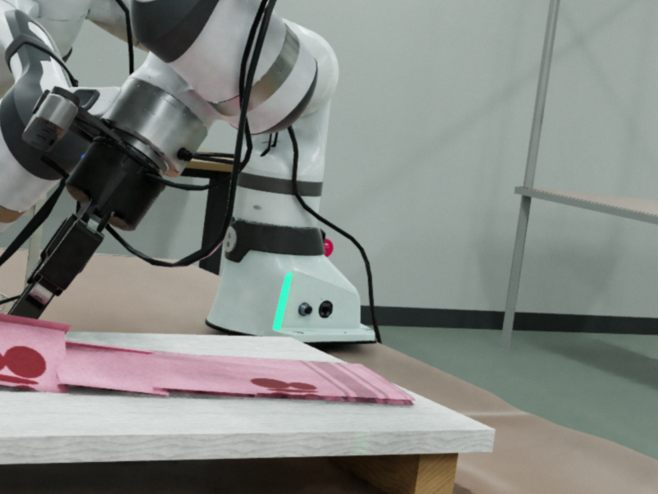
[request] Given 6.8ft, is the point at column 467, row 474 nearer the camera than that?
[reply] Yes.
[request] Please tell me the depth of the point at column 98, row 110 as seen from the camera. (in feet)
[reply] 4.2ft.
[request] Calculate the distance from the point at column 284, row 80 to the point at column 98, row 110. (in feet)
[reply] 0.6ft.
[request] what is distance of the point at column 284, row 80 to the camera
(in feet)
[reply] 4.0ft.
